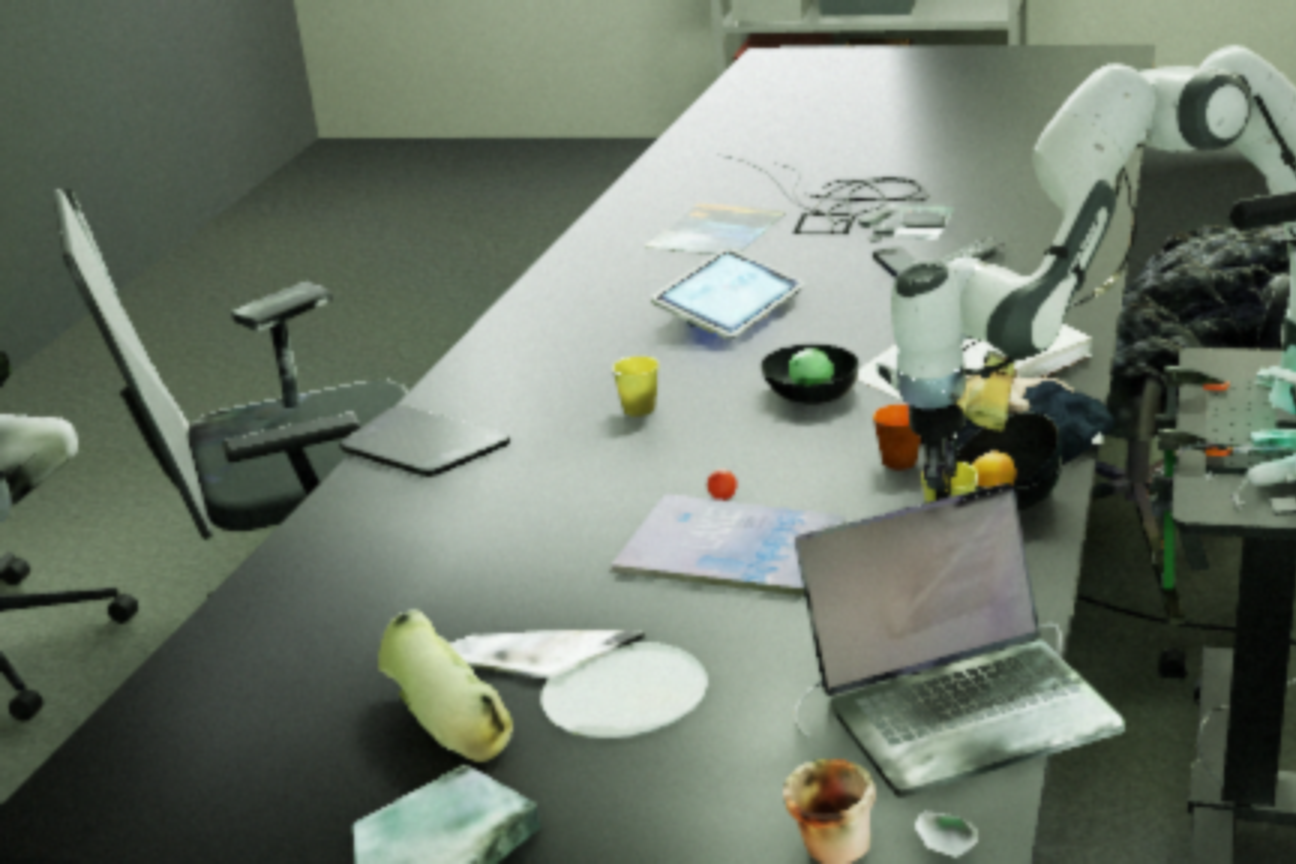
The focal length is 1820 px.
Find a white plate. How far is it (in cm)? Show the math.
Pixel: (661, 676)
Edges: (555, 724), (699, 663)
Apparent span = √((699 − 555)² + (724 − 663)²) = 156 px
Real span ≈ 21.2 cm
Depth = focal length × real span ÷ apparent span = 1820 × 21.2 ÷ 156 = 247.3 cm
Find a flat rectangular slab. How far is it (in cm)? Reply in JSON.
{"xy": [397, 448], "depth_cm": 299.7}
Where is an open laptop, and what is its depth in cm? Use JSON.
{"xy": [925, 592], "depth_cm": 232.6}
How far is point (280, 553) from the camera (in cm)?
273.5
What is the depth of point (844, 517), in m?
2.691
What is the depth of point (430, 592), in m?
2.605
